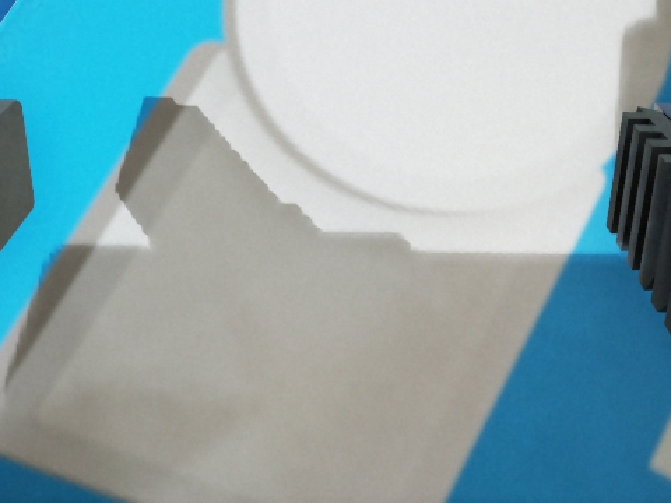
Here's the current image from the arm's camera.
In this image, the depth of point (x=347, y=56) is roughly 128 millimetres.
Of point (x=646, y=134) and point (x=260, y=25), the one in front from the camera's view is point (x=646, y=134).
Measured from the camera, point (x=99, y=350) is 119 millimetres away.
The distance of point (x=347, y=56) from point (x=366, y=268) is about 29 millimetres.
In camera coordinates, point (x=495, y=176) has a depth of 124 millimetres.
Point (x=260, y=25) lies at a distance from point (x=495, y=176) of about 38 millimetres.
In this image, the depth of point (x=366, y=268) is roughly 121 millimetres.
